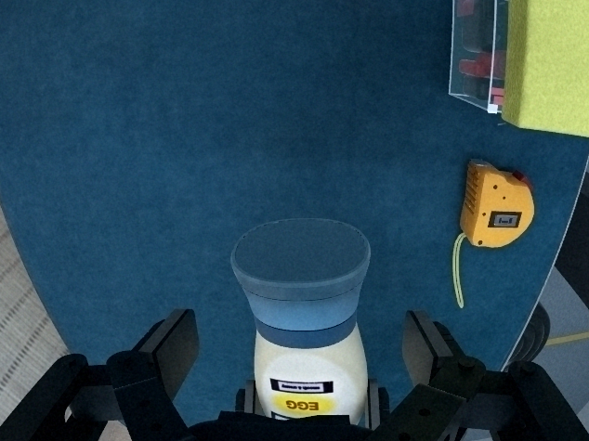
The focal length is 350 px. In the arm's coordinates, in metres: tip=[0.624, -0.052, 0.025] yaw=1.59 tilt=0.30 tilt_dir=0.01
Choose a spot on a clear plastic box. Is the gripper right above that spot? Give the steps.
Clear plastic box: at (482, 38)
Going straight down, the gripper lands at: (299, 319)
Offset right in the image ≈ 0.116 m
Offset up in the image ≈ 0.121 m
Image right, in the arm's axes = (cos(yaw), sin(yaw)) = (cos(1.59), sin(1.59)) = (-0.019, 1.000)
Image up, in the arm's axes = (-sin(yaw), cos(yaw)) = (-1.000, -0.019)
Move = offset right × image right + offset up × image up = 0.116 × (-0.019, 1.000) + 0.121 × (-1.000, -0.019) = (-0.123, 0.114) m
Goal = tip + move = (0.624, -0.052) + (-0.123, 0.114) = (0.501, 0.062) m
Length of the move = √((-0.123)² + 0.114²) = 0.168 m
Lined up (within 0.02 m)? 0.168 ≥ 0.02, so no
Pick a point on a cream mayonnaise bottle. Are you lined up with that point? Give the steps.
Cream mayonnaise bottle: at (298, 346)
Going straight down, the gripper lands at: (299, 319)
Offset right in the image ≈ -0.002 m
Offset up in the image ≈ -0.019 m
Image right, in the arm's axes = (cos(yaw), sin(yaw)) = (cos(1.59), sin(1.59)) = (-0.019, 1.000)
Image up, in the arm's axes = (-sin(yaw), cos(yaw)) = (-1.000, -0.019)
Move = offset right × image right + offset up × image up = -0.002 × (-0.019, 1.000) + (-0.019) × (-1.000, -0.019) = (0.019, -0.002) m
Goal = tip + move = (0.624, -0.052) + (0.019, -0.002) = (0.643, -0.054) m
Length of the move = √(0.019² + (-0.002)²) = 0.019 m
Lined up (within 0.02 m)? 0.019 < 0.02, so yes
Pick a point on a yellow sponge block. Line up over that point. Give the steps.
Yellow sponge block: at (564, 71)
Going straight down, the gripper lands at: (299, 319)
Offset right in the image ≈ 0.155 m
Offset up in the image ≈ 0.109 m
Image right, in the arm's axes = (cos(yaw), sin(yaw)) = (cos(1.59), sin(1.59)) = (-0.019, 1.000)
Image up, in the arm's axes = (-sin(yaw), cos(yaw)) = (-1.000, -0.019)
Move = offset right × image right + offset up × image up = 0.155 × (-0.019, 1.000) + 0.109 × (-1.000, -0.019) = (-0.112, 0.153) m
Goal = tip + move = (0.624, -0.052) + (-0.112, 0.153) = (0.512, 0.101) m
Length of the move = √((-0.112)² + 0.153²) = 0.190 m
Lined up before moving (within 0.02 m)? 0.190 ≥ 0.02, so no
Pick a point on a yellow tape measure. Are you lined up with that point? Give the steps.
Yellow tape measure: at (506, 213)
Going straight down, the gripper lands at: (299, 319)
Offset right in the image ≈ 0.175 m
Offset up in the image ≈ -0.021 m (measured in the arm's xy plane; from this camera angle, the point appears above the landing spot)
Image right, in the arm's axes = (cos(yaw), sin(yaw)) = (cos(1.59), sin(1.59)) = (-0.019, 1.000)
Image up, in the arm's axes = (-sin(yaw), cos(yaw)) = (-1.000, -0.019)
Move = offset right × image right + offset up × image up = 0.175 × (-0.019, 1.000) + (-0.021) × (-1.000, -0.019) = (0.018, 0.175) m
Goal = tip + move = (0.624, -0.052) + (0.018, 0.175) = (0.642, 0.123) m
Length of the move = √(0.018² + 0.175²) = 0.176 m
Lined up (within 0.02 m)? 0.176 ≥ 0.02, so no
